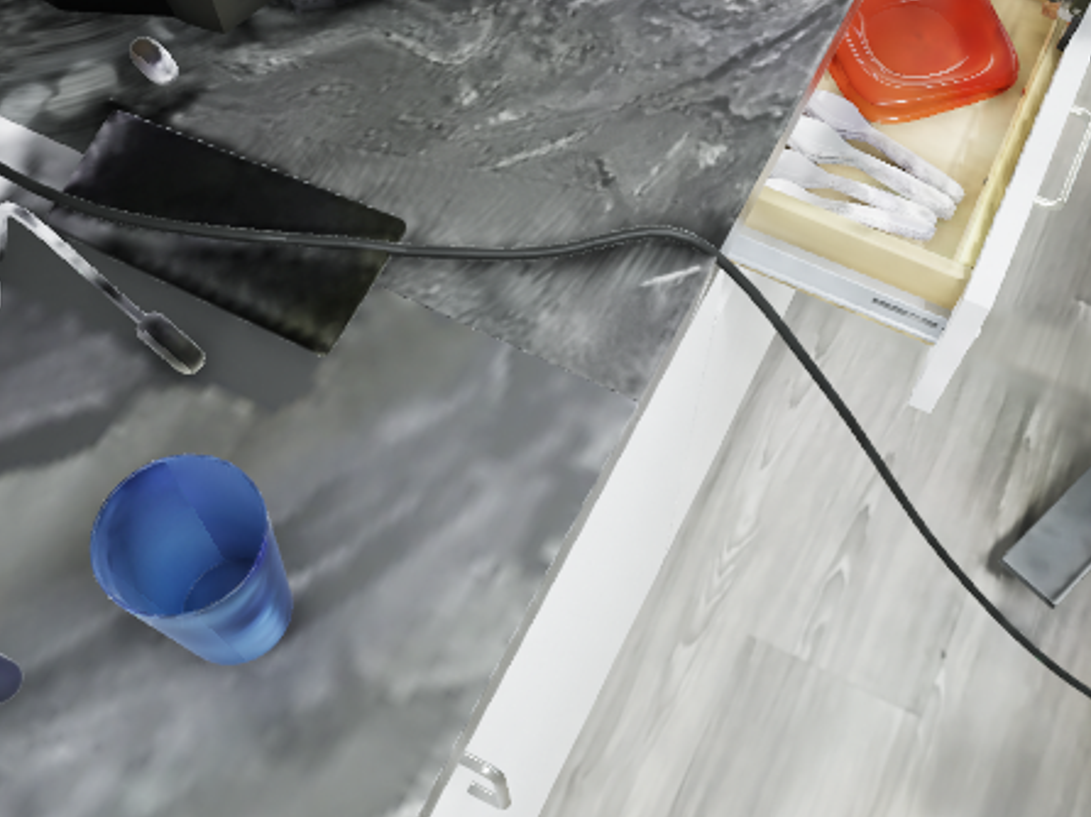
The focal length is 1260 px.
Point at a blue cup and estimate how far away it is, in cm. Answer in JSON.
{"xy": [184, 524], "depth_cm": 64.0}
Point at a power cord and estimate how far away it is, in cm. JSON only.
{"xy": [250, 238], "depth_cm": 77.1}
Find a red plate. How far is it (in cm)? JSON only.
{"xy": [911, 15], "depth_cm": 109.1}
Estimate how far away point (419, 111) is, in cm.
84.1
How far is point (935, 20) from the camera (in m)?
1.089
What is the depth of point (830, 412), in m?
1.707
